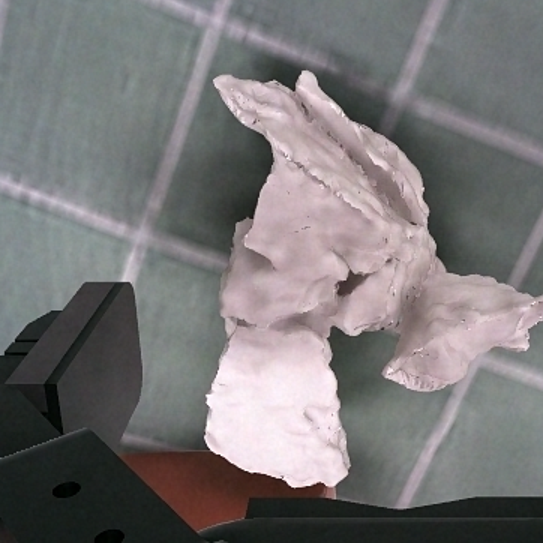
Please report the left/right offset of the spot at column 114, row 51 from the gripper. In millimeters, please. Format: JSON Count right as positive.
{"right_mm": -53}
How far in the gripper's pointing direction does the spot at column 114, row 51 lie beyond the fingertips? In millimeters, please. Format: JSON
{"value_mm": 36}
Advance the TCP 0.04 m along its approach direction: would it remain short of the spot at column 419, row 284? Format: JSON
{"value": false}
